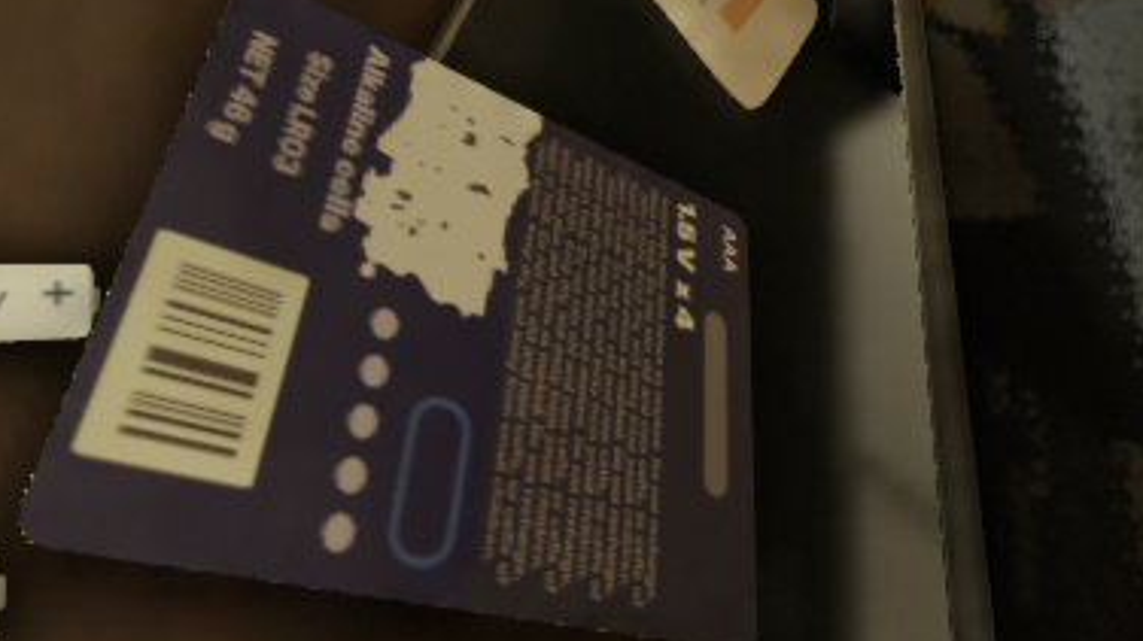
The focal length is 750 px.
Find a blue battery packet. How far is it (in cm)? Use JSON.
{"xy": [411, 366], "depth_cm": 11.3}
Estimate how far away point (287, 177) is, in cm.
11.2
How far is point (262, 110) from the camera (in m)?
0.114
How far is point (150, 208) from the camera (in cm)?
10.0
